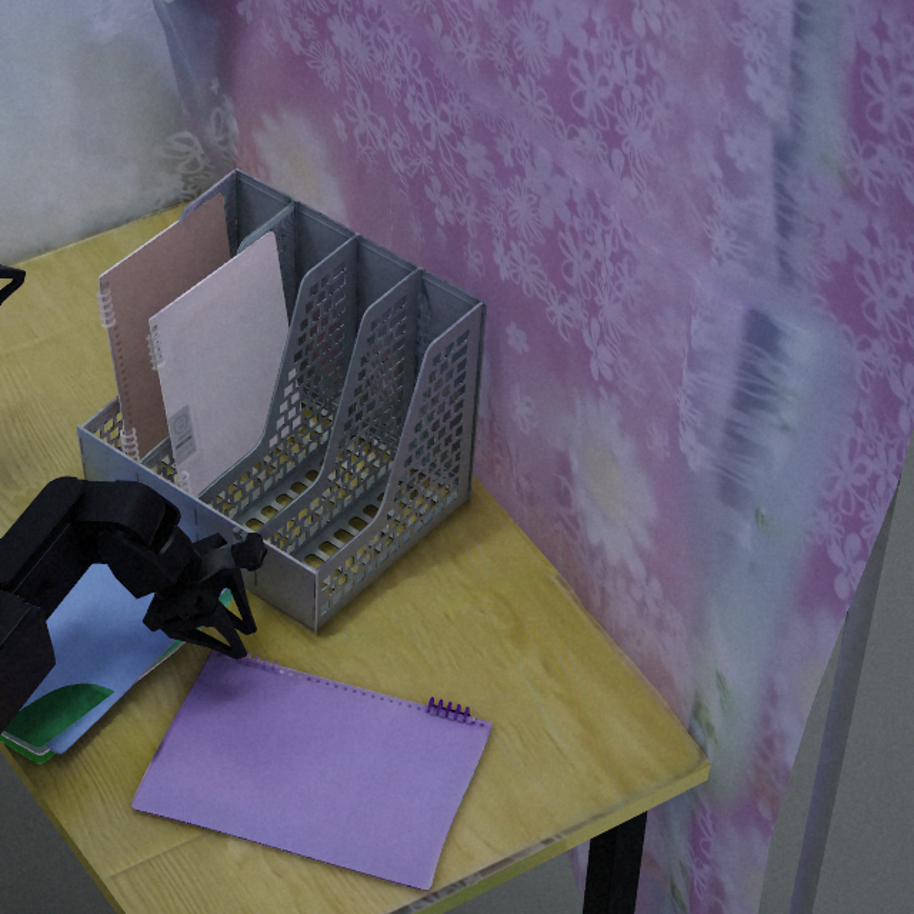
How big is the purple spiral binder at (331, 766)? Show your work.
True size ≈ 29.5 cm
Opposite edges: (171, 721), (459, 802)
Size in the image = √((459 − 171)² + (802 − 721)²) = 299 px
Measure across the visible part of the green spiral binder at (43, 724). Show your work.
True size ≈ 9.4 cm
Opposite edges: (18, 751), (83, 684)
Size in the image = √((83 − 18)² + (751 − 684)²) = 93 px
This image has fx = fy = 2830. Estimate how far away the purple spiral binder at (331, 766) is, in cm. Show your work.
Distance from the camera = focal length × true size / size in the image = 2830 × 29.5 / 299 = 279.2 cm
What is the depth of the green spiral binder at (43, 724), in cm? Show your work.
Distance from the camera = focal length × true size / size in the image = 2830 × 9.4 / 93 = 286.0 cm
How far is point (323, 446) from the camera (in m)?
3.025
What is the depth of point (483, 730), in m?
2.762
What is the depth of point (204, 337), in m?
2.860
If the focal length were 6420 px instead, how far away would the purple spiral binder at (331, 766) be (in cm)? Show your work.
Distance from the camera = focal length × true size / size in the image = 6420 × 29.5 / 299 = 633.4 cm
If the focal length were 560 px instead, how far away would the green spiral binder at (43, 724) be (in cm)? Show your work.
Distance from the camera = focal length × true size / size in the image = 560 × 9.4 / 93 = 56.6 cm
